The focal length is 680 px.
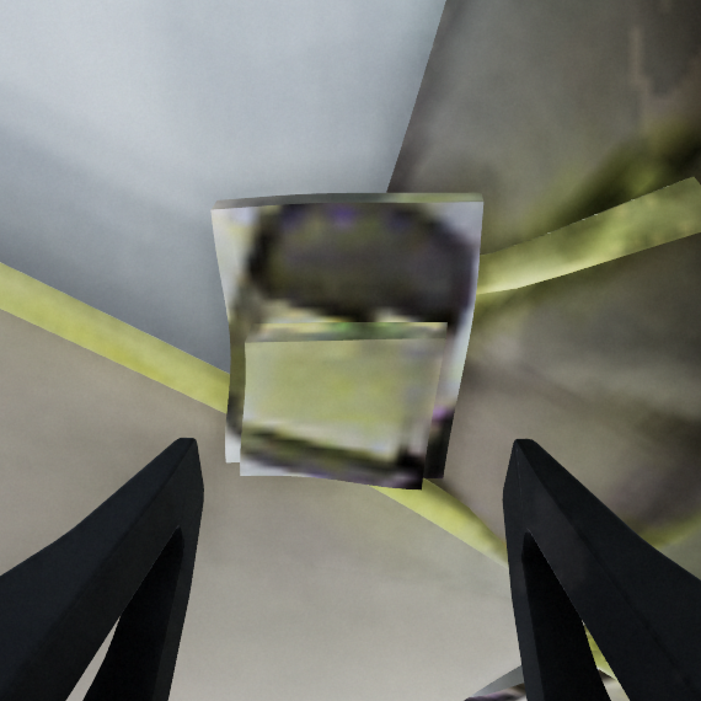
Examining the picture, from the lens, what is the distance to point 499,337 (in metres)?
0.12

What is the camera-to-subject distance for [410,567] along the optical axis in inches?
6.01

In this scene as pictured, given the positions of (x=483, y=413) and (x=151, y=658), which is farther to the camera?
(x=483, y=413)

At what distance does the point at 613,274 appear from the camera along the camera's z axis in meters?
0.11

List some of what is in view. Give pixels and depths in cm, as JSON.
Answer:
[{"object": "small block", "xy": [383, 271], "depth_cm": 11.2}]

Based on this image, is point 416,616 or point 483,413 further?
point 416,616

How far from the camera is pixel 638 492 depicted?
0.452 ft

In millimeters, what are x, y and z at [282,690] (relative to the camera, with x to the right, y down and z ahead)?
(-19, 96, 192)

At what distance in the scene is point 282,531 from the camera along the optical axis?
148 millimetres

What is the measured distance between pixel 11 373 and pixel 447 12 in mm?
102

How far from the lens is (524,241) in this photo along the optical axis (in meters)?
0.11

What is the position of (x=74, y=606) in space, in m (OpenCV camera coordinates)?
(-0.028, 0.026, 0.068)

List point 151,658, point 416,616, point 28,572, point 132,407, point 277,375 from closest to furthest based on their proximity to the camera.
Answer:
point 28,572 < point 151,658 < point 277,375 < point 132,407 < point 416,616

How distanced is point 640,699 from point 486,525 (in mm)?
84

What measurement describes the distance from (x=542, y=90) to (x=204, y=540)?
0.11 m

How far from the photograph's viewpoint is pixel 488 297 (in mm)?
120

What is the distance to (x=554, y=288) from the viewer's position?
0.11 metres

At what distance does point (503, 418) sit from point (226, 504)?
6.1 centimetres
